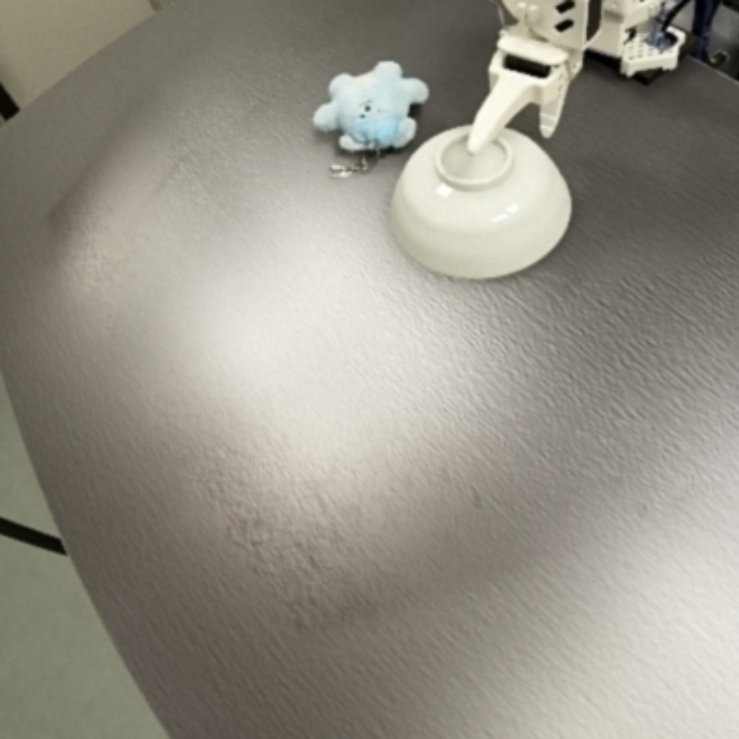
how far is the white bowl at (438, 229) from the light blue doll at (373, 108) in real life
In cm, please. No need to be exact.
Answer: 14 centimetres
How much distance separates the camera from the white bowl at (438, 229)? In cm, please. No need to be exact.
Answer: 39 centimetres
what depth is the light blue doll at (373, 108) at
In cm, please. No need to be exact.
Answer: 45 centimetres
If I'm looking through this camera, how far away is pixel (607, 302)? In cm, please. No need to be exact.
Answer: 37 centimetres
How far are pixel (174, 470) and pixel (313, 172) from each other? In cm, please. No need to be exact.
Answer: 27 centimetres
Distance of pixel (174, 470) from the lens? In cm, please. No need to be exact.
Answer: 40 centimetres
